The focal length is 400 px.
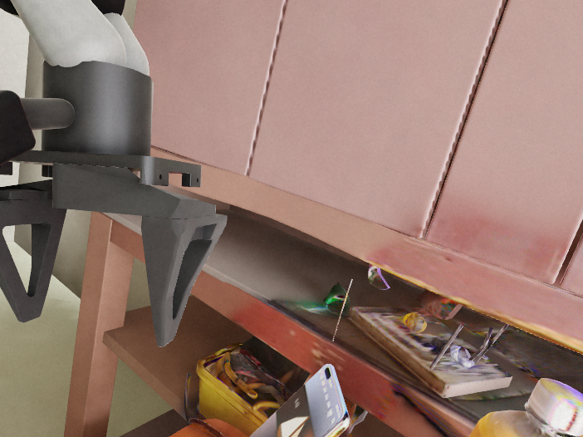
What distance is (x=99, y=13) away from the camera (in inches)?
7.60

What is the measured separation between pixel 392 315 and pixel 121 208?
399 millimetres

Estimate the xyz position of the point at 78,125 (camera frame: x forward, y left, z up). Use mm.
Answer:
(187, 105, 46)

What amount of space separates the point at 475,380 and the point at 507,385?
0.054 m

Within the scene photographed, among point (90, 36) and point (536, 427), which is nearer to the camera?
point (90, 36)

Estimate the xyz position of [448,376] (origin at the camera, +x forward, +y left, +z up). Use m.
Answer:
(0.385, -0.147, -0.151)

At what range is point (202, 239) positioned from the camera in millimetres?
227

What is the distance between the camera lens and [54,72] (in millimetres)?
187

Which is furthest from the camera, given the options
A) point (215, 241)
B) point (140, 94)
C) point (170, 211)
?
point (215, 241)

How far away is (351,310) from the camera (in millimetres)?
491

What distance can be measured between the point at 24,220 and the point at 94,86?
0.097 meters

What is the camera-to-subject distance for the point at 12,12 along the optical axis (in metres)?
0.195

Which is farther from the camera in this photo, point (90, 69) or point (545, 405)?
point (545, 405)

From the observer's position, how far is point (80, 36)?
0.598 feet

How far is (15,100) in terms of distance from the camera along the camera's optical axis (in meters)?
0.137

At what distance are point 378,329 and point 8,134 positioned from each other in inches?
15.85

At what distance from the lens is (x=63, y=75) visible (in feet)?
0.610
